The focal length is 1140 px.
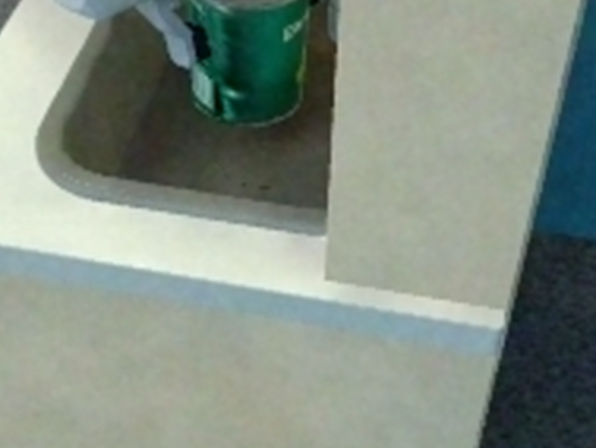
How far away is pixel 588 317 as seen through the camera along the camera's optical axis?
4.302ft

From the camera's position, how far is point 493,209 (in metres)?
0.44

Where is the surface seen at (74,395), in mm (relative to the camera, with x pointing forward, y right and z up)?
(598, -117, -90)

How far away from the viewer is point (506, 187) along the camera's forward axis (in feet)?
1.43

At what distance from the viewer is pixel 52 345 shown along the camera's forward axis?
570 mm

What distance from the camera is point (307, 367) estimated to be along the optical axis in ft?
1.77

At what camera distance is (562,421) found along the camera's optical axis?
3.974 ft

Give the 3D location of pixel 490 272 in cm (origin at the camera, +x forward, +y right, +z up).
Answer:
(47.0, 8.0, -2.0)

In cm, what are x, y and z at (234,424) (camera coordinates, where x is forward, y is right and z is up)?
(58.7, -3.2, -10.3)

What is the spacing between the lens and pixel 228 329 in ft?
1.75

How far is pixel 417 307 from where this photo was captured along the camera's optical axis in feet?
1.59

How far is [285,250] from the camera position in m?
0.51
